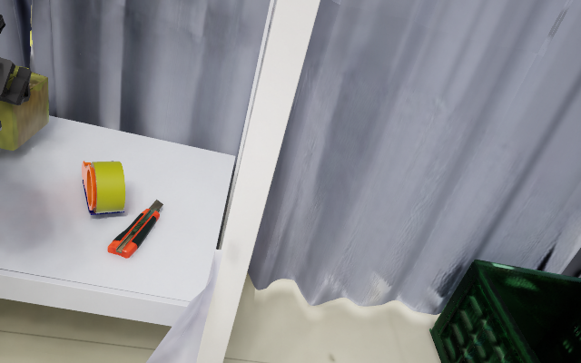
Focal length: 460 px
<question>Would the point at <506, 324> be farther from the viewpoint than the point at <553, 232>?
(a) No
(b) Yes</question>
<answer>(a) No</answer>
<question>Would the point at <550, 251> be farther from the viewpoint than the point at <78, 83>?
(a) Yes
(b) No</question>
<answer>(a) Yes</answer>
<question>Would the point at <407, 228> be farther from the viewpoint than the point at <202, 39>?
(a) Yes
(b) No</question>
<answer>(a) Yes</answer>
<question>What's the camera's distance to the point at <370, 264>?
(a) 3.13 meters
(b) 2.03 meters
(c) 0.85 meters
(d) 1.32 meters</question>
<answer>(d) 1.32 meters</answer>
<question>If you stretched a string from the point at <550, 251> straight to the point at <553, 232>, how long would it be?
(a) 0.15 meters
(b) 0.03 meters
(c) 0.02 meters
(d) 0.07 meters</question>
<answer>(d) 0.07 meters</answer>
